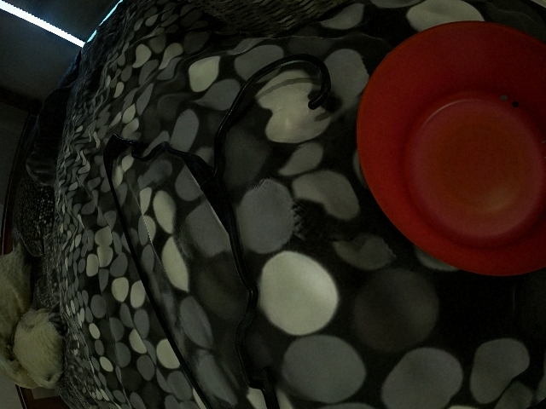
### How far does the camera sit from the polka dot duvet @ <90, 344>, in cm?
22.0

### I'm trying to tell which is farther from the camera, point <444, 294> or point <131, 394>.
point <131, 394>

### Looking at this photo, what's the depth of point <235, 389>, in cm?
12.9

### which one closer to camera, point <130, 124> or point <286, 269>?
point <286, 269>

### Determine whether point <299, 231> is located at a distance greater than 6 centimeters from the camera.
yes

